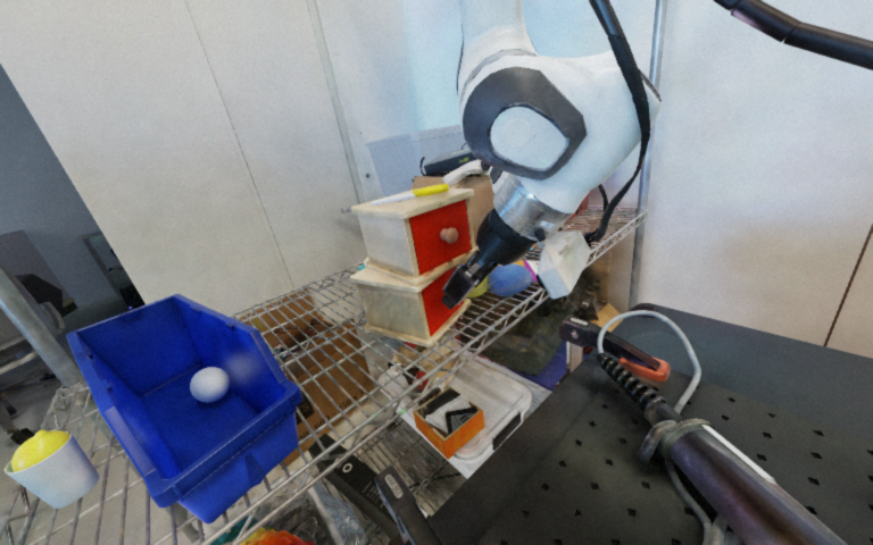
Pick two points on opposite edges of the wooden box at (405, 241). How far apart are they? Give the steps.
True size: about 18.5 cm
Opposite edges: (366, 248), (472, 231)
Apparent size = sqrt((472 - 366)^2 + (248 - 231)^2) = 107 px
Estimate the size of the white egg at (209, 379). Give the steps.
True size: about 4.7 cm
Opposite edges: (209, 367), (209, 401)
Apparent size = 401 - 367 = 34 px
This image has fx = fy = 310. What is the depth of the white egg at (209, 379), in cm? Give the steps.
Depth = focal length * true size / apparent size = 310 * 4.7 / 34 = 42.9 cm
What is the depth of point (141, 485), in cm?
118.3
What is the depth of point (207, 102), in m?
1.10
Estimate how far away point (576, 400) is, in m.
0.32
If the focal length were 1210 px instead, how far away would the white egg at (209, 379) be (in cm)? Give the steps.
Depth = focal length * true size / apparent size = 1210 * 4.7 / 34 = 167.3 cm
